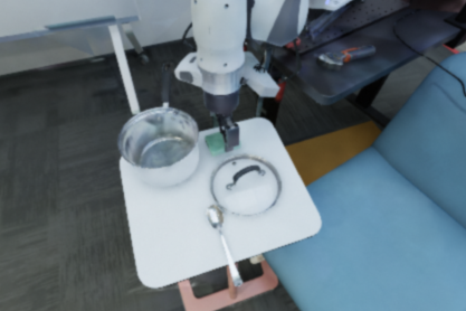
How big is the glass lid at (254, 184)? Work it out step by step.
Actual span ≈ 16.5 cm
Edges: (210, 184), (281, 184)
Span in the image = 281 − 210 = 71 px
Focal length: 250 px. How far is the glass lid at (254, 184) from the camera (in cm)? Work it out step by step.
Depth = focal length × actual span / span in the image = 250 × 16.5 / 71 = 58.1 cm
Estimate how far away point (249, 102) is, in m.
1.633
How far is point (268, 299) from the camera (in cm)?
102.5
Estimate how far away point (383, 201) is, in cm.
75.3
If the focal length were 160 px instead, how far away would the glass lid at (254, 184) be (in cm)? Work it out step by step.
Depth = focal length × actual span / span in the image = 160 × 16.5 / 71 = 37.2 cm
